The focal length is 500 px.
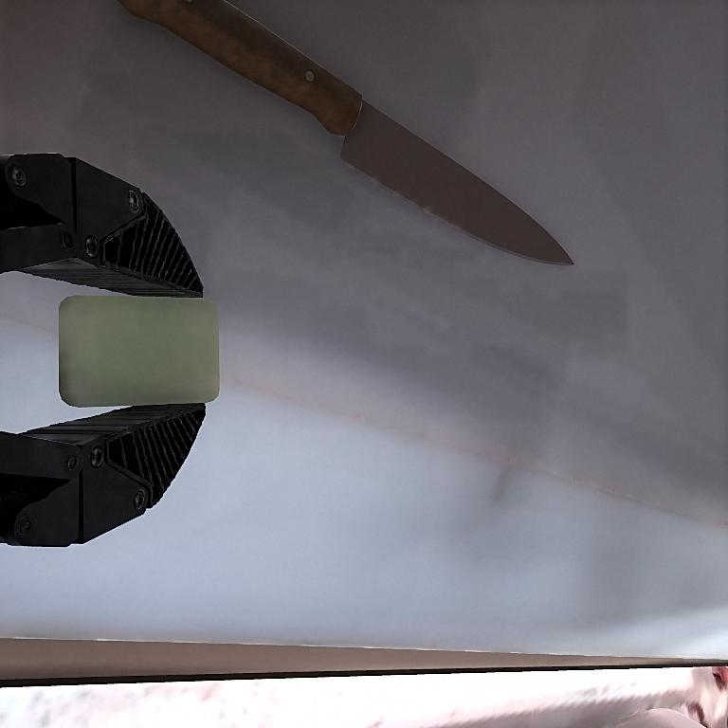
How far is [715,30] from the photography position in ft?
1.485

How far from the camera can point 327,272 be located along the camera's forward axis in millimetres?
270

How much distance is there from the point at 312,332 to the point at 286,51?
0.446 ft

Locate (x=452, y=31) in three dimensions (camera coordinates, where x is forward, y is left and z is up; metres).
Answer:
(0.308, -0.055, 0.204)

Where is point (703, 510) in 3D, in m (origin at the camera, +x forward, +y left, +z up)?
(0.465, -0.316, -0.136)

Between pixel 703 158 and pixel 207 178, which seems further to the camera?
pixel 703 158

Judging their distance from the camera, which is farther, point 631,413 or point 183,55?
point 631,413

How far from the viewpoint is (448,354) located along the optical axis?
1.026ft

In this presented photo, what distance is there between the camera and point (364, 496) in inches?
11.24

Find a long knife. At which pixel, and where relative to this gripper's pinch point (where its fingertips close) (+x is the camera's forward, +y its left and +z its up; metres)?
(235, 45), offset (0.037, -0.014, 0.140)

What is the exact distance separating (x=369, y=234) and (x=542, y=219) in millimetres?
143

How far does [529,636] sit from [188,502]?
10.44 inches

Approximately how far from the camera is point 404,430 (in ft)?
0.977

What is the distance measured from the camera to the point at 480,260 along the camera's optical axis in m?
0.323

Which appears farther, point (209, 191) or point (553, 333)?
point (553, 333)

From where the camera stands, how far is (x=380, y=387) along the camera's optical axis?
0.948 ft

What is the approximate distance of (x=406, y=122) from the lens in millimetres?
293

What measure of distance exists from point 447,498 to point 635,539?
20.7 centimetres
